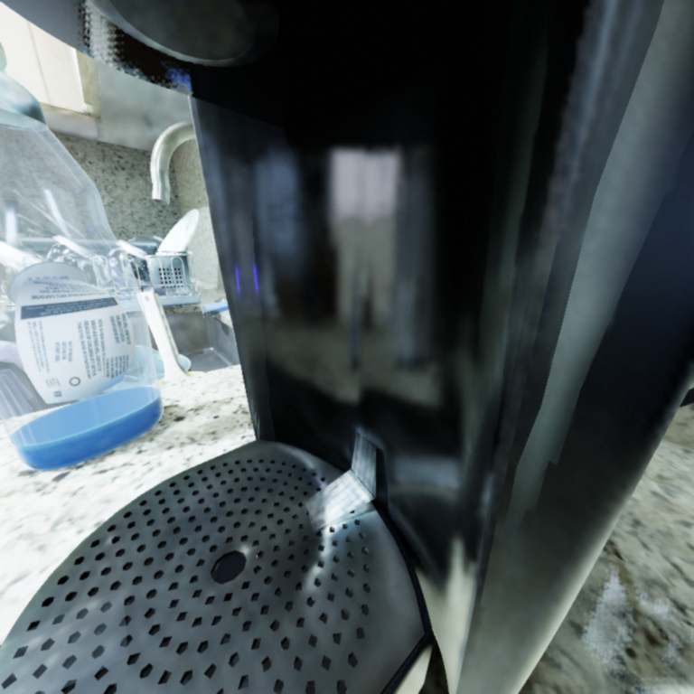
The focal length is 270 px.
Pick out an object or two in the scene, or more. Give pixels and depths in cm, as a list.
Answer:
- dish rack (177, 300): 73.4 cm
- beige panel (82, 70): 69.8 cm

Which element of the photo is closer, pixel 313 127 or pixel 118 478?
pixel 313 127

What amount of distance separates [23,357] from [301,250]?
0.182 meters

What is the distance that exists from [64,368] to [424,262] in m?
0.228

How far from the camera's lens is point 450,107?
0.206 feet

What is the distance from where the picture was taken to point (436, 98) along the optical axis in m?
0.067

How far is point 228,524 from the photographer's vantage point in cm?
11.4

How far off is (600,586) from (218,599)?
0.166 m

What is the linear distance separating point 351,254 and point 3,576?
21.5 centimetres

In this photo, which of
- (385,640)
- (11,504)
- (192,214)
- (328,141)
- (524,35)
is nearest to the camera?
(524,35)

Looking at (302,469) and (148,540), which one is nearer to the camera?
(148,540)

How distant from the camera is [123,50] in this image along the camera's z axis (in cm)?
6.8

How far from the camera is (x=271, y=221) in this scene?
0.123 meters

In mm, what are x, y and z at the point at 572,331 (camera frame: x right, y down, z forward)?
(32, -2, 38)

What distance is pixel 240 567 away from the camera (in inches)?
3.94

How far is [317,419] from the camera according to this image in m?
0.152

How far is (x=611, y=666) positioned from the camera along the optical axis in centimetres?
10.0

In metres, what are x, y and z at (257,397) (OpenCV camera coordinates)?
(-0.053, 0.030, 0.160)
